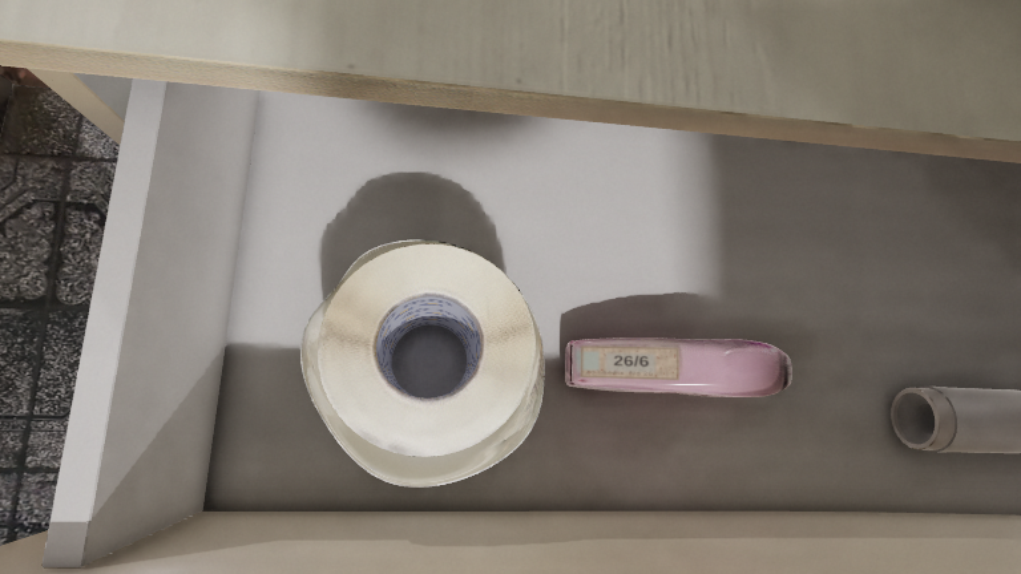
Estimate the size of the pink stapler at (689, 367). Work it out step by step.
True span ≈ 10.9 cm
Edge pixels: (565, 365), (792, 369)
Span in the image = √((792 − 565)² + (369 − 365)²) = 227 px
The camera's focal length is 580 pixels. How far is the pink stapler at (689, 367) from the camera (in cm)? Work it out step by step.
Distance from the camera = focal length × true span / span in the image = 580 × 10.9 / 227 = 27.9 cm
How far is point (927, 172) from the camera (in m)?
0.370
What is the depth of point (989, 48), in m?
0.213
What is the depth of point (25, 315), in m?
1.139
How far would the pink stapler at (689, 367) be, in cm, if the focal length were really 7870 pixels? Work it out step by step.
Distance from the camera = focal length × true span / span in the image = 7870 × 10.9 / 227 = 377.9 cm
